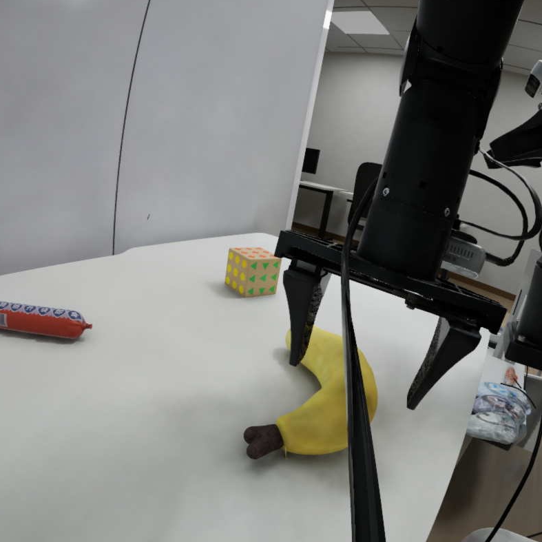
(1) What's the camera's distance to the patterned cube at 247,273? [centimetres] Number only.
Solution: 48.8
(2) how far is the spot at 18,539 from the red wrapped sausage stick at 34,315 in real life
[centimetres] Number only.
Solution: 22.7
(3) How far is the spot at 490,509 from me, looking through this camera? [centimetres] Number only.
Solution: 92.3
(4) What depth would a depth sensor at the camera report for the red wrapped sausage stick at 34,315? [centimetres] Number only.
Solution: 30.3
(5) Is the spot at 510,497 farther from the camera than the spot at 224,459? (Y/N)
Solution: Y.
